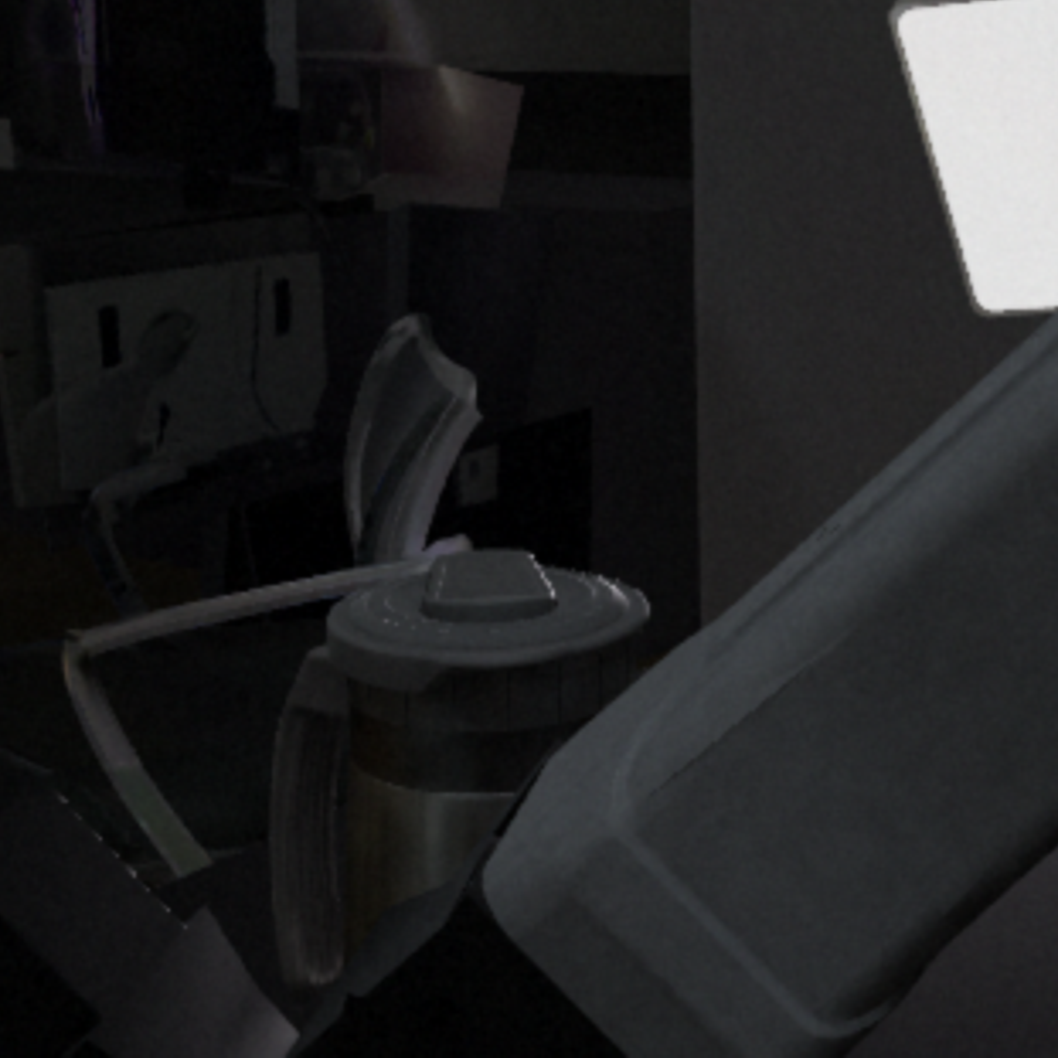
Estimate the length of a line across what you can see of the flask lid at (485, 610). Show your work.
Real size ≈ 8.1 cm
Edges: (326, 648), (612, 580)
Size in the image = sqrt((612 - 326)^2 + (648 - 580)^2) = 294 px
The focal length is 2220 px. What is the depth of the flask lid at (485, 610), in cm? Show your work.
Distance = focal length * real size / size in the image = 2220 * 8.1 / 294 = 61.2 cm
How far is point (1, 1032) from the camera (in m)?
0.344
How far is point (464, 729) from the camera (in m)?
0.567
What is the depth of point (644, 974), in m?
0.312
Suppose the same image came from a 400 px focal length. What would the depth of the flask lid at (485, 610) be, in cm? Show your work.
Distance = focal length * real size / size in the image = 400 * 8.1 / 294 = 11.0 cm
